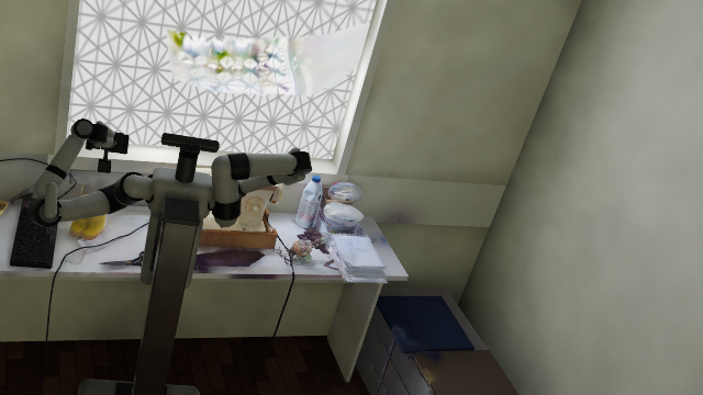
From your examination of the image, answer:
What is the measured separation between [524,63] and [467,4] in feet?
1.41

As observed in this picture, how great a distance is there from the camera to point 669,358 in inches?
115.31

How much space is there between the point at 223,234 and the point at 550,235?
1.45 m

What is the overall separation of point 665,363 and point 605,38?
1.33m

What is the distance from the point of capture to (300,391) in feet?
12.12

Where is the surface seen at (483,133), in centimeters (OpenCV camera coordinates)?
(61.0, -29.6, 370.3)

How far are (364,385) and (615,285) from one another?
4.266 ft

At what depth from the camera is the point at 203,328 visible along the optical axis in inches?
149.77

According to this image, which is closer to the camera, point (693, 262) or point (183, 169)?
point (183, 169)

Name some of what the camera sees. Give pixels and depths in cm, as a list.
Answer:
- white bottle (311, 191): 343.4 cm
- spiral notebook (359, 248): 336.4 cm
- white plastic bag (346, 215): 342.5 cm
- dark purple fabric (243, 256): 318.4 cm

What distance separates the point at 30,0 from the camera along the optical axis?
2.76 meters

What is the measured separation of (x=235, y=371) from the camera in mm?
3695

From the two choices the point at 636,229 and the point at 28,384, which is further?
the point at 28,384

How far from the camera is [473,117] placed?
11.933ft

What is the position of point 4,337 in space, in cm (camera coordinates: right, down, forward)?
(-149.7, 60.5, 347.2)

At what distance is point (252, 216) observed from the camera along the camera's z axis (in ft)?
10.71

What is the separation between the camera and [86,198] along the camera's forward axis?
8.359ft

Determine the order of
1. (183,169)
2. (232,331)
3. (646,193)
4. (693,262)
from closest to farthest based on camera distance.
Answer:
(183,169)
(693,262)
(646,193)
(232,331)
